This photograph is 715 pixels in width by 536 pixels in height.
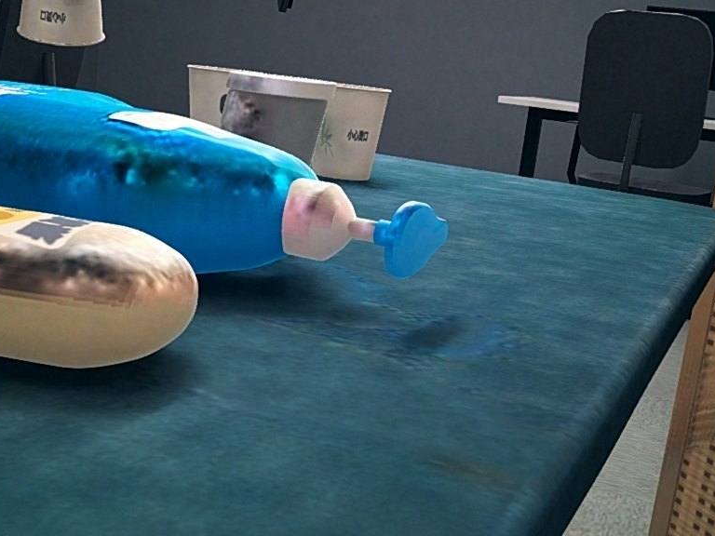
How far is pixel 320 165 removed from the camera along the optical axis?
89.0 centimetres

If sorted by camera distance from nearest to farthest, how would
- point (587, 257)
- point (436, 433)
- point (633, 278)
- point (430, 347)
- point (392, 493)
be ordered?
point (392, 493), point (436, 433), point (430, 347), point (633, 278), point (587, 257)

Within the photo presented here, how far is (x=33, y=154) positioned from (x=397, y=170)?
2.008ft

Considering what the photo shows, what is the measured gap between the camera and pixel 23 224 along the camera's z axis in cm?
31.6

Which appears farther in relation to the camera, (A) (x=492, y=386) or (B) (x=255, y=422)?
(A) (x=492, y=386)

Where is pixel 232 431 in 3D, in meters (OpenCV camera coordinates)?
(-0.036, 0.047, 0.284)

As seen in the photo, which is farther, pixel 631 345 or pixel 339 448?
pixel 631 345

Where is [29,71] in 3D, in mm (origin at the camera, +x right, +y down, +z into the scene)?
(-901, -541, 2722)

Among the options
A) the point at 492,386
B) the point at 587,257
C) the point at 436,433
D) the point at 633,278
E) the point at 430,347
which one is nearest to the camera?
the point at 436,433

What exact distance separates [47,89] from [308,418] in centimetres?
30.2

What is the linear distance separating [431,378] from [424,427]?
0.165 ft

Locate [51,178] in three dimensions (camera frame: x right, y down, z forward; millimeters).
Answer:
(-132, -39, 428)

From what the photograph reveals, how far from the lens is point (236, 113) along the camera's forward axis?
0.608m

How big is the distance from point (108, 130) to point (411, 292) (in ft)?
0.530

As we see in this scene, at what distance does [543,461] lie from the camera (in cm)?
29.2

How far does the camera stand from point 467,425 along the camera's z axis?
31.3 centimetres

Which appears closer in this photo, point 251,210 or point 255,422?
point 255,422

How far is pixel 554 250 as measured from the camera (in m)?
0.652

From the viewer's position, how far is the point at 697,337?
1354mm

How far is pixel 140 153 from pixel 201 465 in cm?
19.1

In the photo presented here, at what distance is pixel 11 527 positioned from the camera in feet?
0.707

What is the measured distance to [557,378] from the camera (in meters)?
0.374

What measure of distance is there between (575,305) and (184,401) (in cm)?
25.5
